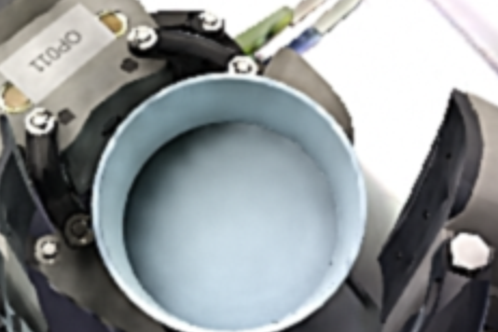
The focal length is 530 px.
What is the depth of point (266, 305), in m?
0.15
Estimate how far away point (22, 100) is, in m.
0.15
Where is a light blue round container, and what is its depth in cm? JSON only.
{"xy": [244, 216], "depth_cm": 15.7}
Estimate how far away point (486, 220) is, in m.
0.08
